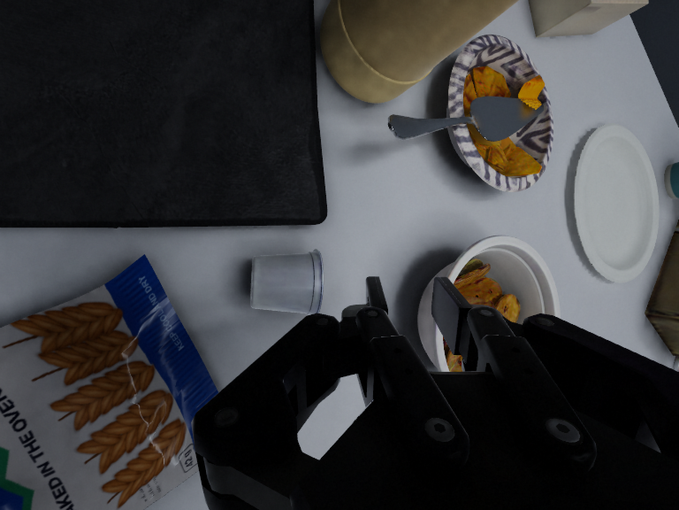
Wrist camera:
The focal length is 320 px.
(1) Estimate the true distance between the small white container at pixel (294,293) and the white plate at pixel (602,183). Report lengths in cm. Don't use digits.
Solution: Forty-eight centimetres
(2) How far away from the viewer does the small white container at pixel (294,293) sit (cm)? Don't use digits.
Solution: Twenty-one centimetres
(3) Measure the width of the small white container at pixel (294,293) from the image. Report lengths in cm. Don't use digits.
Solution: Five centimetres
(4) Estimate the distance between the camera and the white plate. Report lengths in cm. Don't use digits.
Solution: Forty-five centimetres
